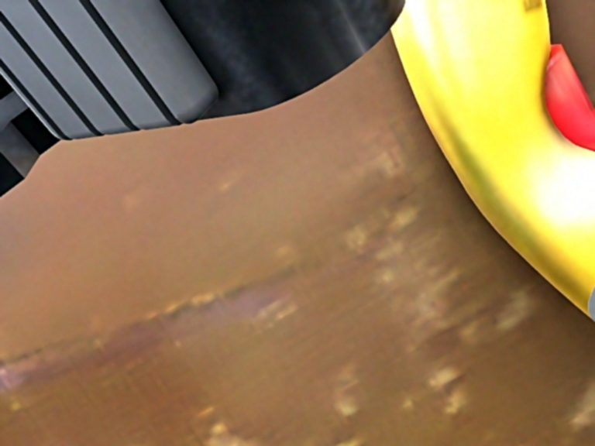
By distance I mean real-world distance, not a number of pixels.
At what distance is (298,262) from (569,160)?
0.093m

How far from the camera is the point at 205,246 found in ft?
0.785

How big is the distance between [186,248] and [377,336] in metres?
0.072

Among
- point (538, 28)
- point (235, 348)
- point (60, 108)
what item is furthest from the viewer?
point (235, 348)

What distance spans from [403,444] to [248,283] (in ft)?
0.265

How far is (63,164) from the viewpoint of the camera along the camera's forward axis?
0.235 metres

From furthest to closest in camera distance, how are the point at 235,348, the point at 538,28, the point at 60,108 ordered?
the point at 235,348 > the point at 538,28 > the point at 60,108

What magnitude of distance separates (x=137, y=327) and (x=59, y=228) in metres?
0.043

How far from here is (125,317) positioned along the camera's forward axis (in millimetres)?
247

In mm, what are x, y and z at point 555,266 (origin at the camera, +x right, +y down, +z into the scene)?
(72, 12, 198)

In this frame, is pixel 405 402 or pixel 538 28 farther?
pixel 405 402

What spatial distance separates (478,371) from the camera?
0.802 ft

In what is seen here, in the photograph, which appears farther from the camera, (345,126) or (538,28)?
(345,126)

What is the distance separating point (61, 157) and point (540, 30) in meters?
0.153

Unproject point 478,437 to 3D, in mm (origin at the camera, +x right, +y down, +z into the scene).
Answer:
(64, 76, 250)

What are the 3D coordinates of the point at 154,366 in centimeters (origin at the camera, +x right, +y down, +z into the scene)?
(-5.1, 5.1, 25.1)

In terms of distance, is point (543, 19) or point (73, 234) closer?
point (543, 19)

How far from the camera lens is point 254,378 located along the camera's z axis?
0.250 metres

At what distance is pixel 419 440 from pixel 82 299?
0.422ft

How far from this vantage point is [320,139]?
0.229m

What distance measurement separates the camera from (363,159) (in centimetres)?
23.0

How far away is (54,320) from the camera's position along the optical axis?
0.249 meters

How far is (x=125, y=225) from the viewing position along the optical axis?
0.785 feet
